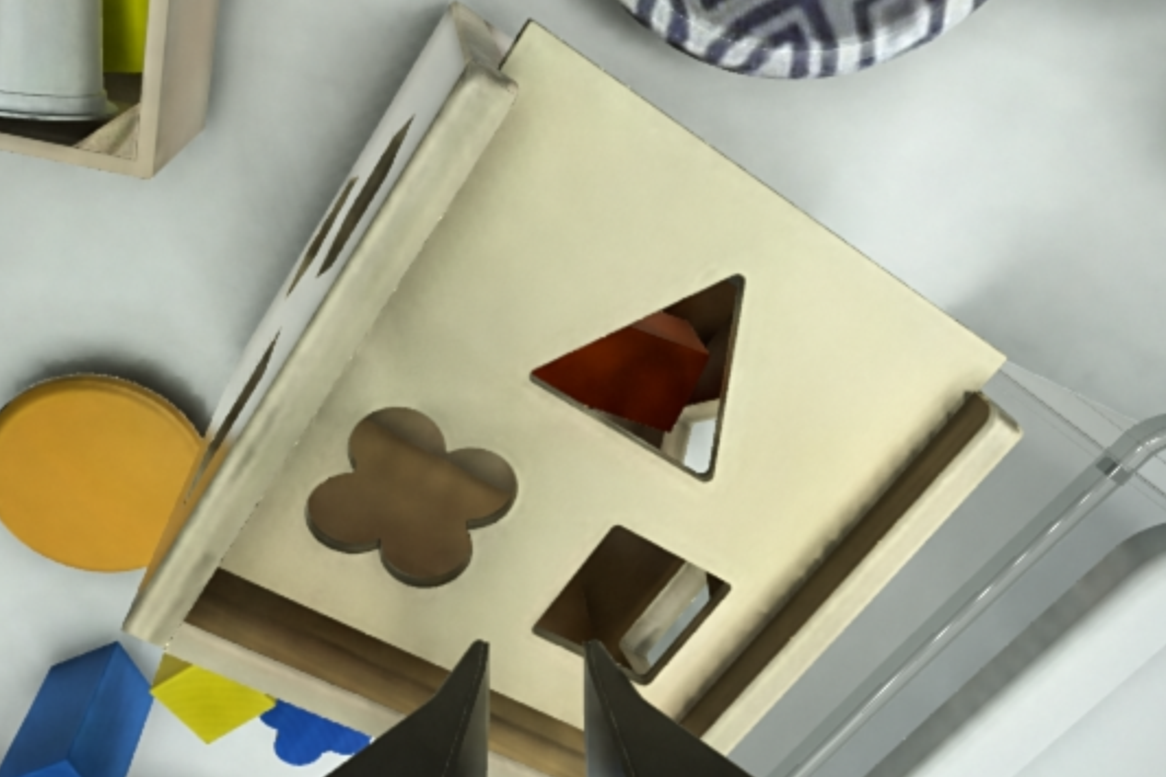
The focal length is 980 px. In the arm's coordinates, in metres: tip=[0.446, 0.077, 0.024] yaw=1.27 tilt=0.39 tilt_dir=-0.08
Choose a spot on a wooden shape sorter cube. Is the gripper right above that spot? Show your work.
Wooden shape sorter cube: at (403, 535)
Where the gripper would land: (515, 519)
Gap right in the image ≈ -0.029 m
Gap up in the image ≈ -0.042 m
Image right, in the arm's axes = (cos(yaw), sin(yaw)) = (cos(1.27), sin(1.27)) = (0.296, 0.955)
Image up, in the arm's axes = (-sin(yaw), cos(yaw)) = (-0.955, 0.296)
Move = gap right × image right + gap up × image up = -0.029 × (0.296, 0.955) + (-0.042) × (-0.955, 0.296) = (0.032, -0.040) m
Goal = tip + move = (0.446, 0.077) + (0.032, -0.040) = (0.478, 0.037) m
Distance to move = √(0.032² + (-0.040)²) = 0.051 m
Lined up (within 0.02 m)? 0.051 ≥ 0.02, so no
